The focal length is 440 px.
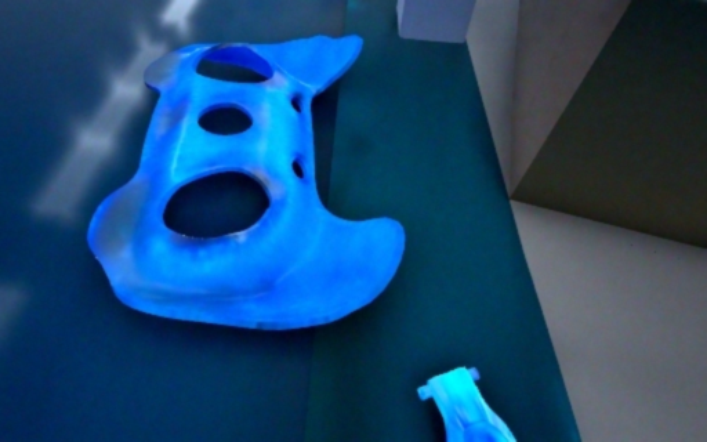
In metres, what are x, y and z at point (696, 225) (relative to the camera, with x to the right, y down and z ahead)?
(0.120, 0.002, 0.153)

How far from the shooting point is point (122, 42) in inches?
8.76

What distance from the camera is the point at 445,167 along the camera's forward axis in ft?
0.590

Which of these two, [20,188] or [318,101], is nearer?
[20,188]

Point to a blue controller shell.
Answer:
(316, 252)

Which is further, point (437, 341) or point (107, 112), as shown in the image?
point (107, 112)

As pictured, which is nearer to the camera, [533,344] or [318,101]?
[533,344]

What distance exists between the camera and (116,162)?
169mm

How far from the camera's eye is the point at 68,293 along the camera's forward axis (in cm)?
13.2

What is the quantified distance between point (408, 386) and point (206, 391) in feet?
0.180

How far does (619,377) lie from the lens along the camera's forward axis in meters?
0.127

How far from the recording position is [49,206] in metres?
0.153

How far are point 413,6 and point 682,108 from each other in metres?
0.150

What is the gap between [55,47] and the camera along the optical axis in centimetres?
21.5

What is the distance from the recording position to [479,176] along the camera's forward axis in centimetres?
17.8

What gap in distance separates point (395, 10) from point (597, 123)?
173mm

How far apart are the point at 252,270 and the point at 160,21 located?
180mm

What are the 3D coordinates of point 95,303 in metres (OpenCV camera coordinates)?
(-0.077, 0.025, 0.131)
